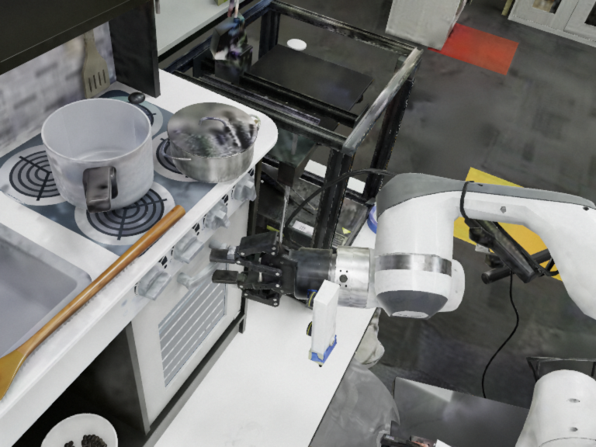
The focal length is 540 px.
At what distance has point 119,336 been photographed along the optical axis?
0.704 meters

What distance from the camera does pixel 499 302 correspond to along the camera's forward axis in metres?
2.463

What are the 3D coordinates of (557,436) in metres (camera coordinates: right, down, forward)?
(0.366, 0.300, 0.759)

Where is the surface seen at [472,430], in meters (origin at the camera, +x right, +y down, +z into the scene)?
(0.390, 0.463, 1.207)

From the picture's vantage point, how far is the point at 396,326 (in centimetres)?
230.2

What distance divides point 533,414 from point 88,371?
0.693 meters

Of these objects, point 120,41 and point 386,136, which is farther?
point 386,136

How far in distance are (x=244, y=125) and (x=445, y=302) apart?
350 millimetres

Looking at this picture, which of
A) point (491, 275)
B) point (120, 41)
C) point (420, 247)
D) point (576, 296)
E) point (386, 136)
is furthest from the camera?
point (386, 136)

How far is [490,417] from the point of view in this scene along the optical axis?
123.5 cm

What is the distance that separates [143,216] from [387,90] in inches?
22.50

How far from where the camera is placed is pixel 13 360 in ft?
1.677

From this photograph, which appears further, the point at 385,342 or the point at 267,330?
the point at 385,342

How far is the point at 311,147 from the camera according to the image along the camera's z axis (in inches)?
40.09

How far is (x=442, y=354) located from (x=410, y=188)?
68.28 inches

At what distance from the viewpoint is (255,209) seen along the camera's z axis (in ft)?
2.978

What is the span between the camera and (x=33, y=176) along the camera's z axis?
0.699 metres

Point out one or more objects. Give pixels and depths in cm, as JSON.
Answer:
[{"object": "slotted spatula", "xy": [92, 67], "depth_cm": 79.4}, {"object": "steel pot lid", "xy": [186, 126], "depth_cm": 71.5}, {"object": "hob knob", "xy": [151, 281], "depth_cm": 66.3}, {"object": "grey pot", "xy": [97, 170], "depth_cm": 60.4}, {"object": "white bowl", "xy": [93, 424], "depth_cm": 89.9}, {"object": "wooden spoon", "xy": [7, 361], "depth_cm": 51.0}]
